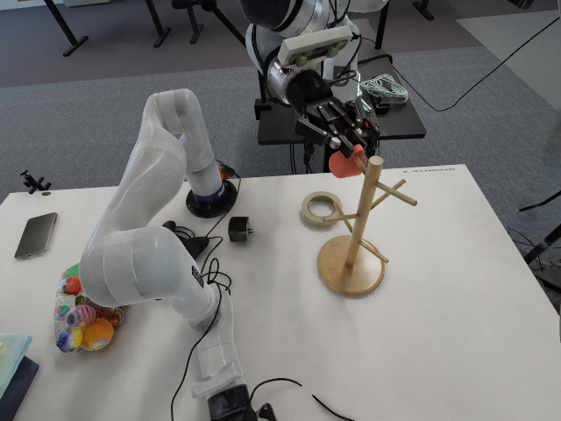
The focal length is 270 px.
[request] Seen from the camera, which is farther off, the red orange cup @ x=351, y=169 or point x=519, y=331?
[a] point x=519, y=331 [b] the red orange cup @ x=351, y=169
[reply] [a]
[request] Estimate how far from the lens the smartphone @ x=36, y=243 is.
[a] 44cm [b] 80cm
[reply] [b]
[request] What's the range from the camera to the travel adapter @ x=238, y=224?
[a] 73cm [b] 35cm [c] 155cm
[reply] [a]
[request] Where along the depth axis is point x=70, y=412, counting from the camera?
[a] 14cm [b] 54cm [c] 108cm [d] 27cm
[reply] [b]
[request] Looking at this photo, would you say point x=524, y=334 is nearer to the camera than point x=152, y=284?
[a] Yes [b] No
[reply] [b]
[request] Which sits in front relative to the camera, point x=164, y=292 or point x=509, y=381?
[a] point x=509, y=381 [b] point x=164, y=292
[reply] [b]
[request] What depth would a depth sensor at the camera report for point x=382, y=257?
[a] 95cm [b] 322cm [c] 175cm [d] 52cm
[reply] [d]
